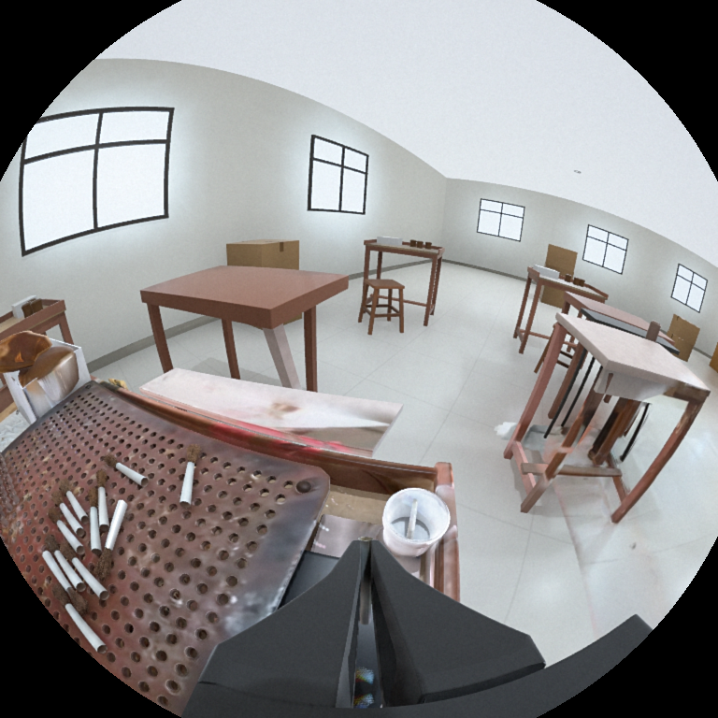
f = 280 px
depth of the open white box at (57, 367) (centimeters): 21.0
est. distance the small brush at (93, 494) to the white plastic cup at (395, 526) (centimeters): 25.4
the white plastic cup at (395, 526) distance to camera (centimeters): 19.1
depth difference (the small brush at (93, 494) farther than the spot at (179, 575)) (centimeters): 2.4
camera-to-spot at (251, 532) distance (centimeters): 14.5
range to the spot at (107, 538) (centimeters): 10.3
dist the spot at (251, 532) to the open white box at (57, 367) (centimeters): 35.7
